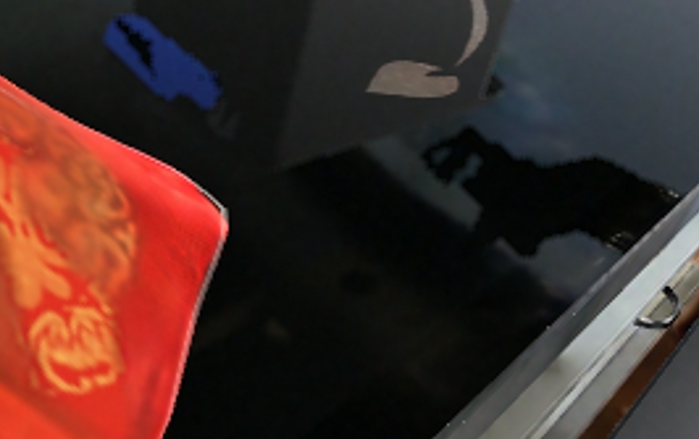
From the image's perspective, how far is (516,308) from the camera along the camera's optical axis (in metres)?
0.224

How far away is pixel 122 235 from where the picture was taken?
0.580ft

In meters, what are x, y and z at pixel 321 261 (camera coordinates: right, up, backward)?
(-0.008, -0.011, -0.216)

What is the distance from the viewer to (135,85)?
262mm

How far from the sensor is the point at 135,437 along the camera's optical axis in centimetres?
15.2

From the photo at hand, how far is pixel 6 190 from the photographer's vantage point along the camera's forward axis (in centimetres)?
15.8

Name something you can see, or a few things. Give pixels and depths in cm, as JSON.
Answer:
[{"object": "red drawstring pouch", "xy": [53, 277], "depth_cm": 15.4}]

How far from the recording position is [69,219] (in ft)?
0.547

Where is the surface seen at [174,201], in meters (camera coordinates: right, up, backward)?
(-0.044, 0.005, -0.201)

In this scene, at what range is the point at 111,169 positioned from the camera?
192mm

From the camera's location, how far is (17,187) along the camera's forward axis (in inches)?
6.31
